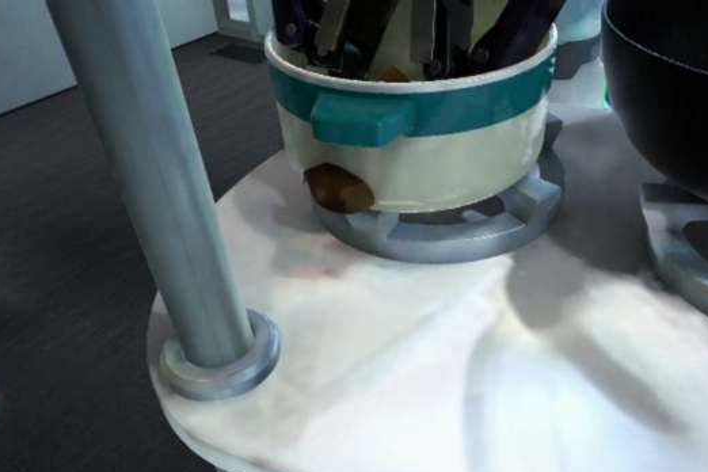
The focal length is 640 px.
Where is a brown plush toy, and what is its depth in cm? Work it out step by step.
Position in the image: (349, 194)
Edges: (327, 210), (347, 171)
Size in the image = √((347 − 327)² + (210 − 171)²) = 44 px
Physical size ≈ 1.8 cm
Distance from the camera = focal length × physical size / size in the image = 640 × 1.8 / 44 = 26.2 cm
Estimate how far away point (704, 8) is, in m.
0.328
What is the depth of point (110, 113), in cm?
16.3
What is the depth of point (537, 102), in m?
0.256
